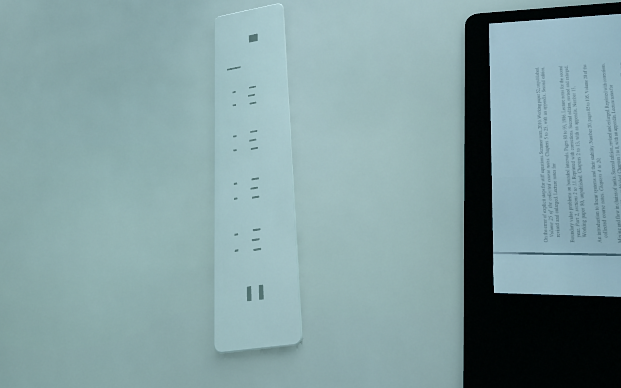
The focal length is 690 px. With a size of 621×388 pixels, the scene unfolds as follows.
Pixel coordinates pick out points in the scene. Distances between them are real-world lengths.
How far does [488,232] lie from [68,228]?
1.077 feet

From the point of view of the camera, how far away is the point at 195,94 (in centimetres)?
58.0

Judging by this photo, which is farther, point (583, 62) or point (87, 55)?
point (87, 55)

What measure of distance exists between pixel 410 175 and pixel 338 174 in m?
0.05

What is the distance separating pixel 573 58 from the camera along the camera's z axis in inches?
19.71

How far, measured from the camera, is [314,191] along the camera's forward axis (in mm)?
516

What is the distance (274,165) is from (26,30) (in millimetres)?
313

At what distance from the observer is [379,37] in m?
0.56

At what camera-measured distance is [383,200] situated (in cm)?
50.0

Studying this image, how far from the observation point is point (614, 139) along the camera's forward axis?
469 millimetres

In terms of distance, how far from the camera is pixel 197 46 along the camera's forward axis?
0.60 metres

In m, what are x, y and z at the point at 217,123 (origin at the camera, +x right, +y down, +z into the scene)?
(-0.076, -0.058, 0.559)

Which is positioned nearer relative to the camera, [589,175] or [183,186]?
[589,175]

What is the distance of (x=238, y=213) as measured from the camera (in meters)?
0.52

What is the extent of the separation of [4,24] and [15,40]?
29 mm

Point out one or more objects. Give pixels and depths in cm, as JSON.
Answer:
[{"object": "white power strip", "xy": [249, 310], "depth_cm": 48.7}]

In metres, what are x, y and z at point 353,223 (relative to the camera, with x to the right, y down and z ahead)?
(0.031, 0.021, 0.498)
